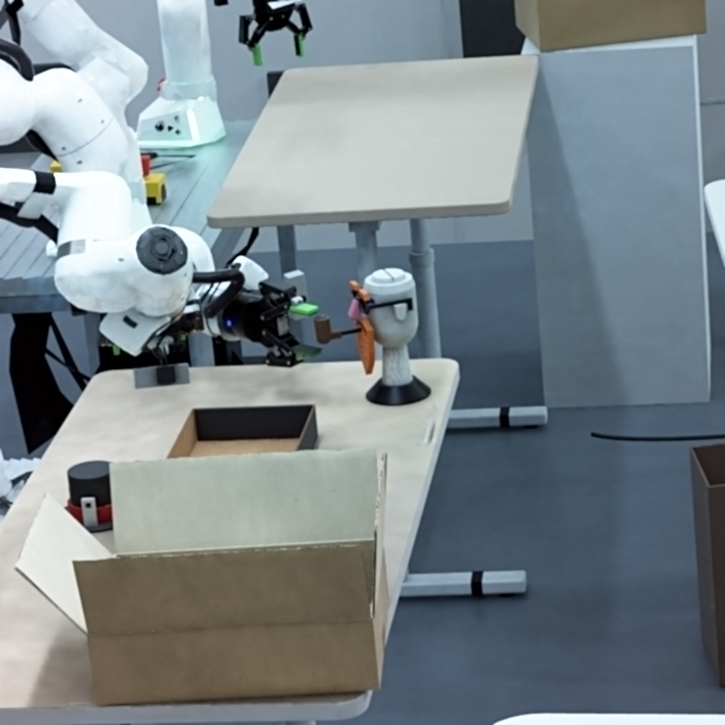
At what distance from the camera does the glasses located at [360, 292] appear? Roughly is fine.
4.3 meters
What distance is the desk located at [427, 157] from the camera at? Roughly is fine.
5.7 meters
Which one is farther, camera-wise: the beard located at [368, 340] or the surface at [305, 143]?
the surface at [305, 143]
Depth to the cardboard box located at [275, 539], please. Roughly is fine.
3.6 meters
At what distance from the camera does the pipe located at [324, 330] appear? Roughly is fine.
4.3 meters
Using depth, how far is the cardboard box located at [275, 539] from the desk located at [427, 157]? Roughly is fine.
2.3 meters
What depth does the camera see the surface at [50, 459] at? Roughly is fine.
4.2 meters
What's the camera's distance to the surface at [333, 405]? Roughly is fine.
4.4 meters
